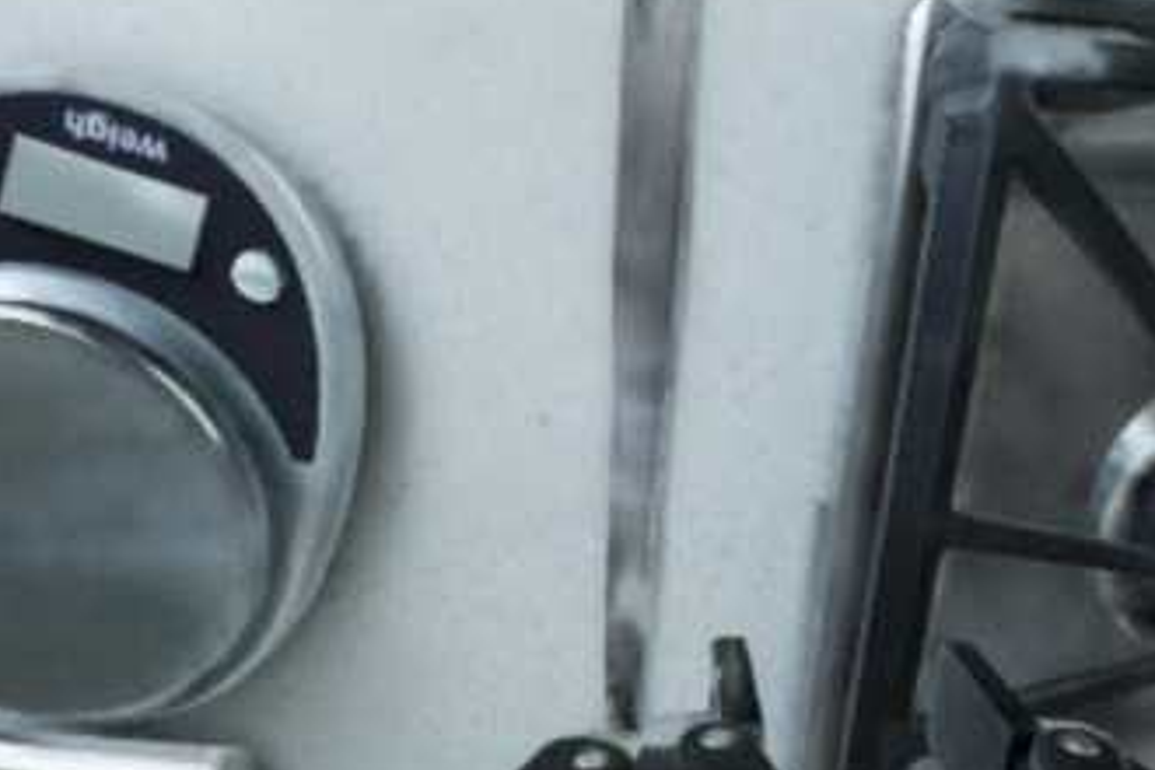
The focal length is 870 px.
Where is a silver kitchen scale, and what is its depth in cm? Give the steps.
Position in the image: (127, 404)
Opposite edges: (29, 713), (135, 77)
Span in the image = sqrt((135 - 29)^2 + (713 - 77)^2) = 645 px
True span ≈ 19.2 cm
Depth = focal length * true span / span in the image = 870 * 19.2 / 645 = 25.9 cm
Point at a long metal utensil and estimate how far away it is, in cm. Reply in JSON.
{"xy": [645, 362], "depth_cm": 27.4}
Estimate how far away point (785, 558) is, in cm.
29.6
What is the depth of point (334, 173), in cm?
26.2
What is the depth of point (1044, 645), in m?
0.333
